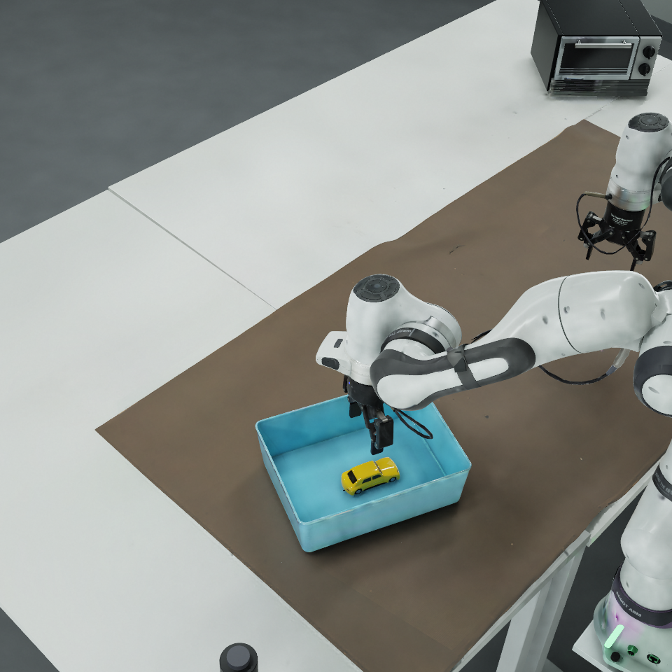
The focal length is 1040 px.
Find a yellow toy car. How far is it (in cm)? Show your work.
Pixel: (384, 472)
Endpoints: (342, 485), (396, 466)
Apparent size = sqrt((396 - 342)**2 + (485 - 466)**2) = 57 px
Physical size ~ 10.5 cm
Depth = focal length * physical size / apparent size = 1040 * 10.5 / 57 = 191.6 cm
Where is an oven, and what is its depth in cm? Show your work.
Pixel: (599, 61)
Endpoints: (531, 48), (659, 48)
Apparent size = 659 - 531 = 128 px
Physical size ~ 36.7 cm
Depth = focal length * physical size / apparent size = 1040 * 36.7 / 128 = 298.2 cm
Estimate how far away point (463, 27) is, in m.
3.175
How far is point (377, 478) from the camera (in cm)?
187.4
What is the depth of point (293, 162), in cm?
261.0
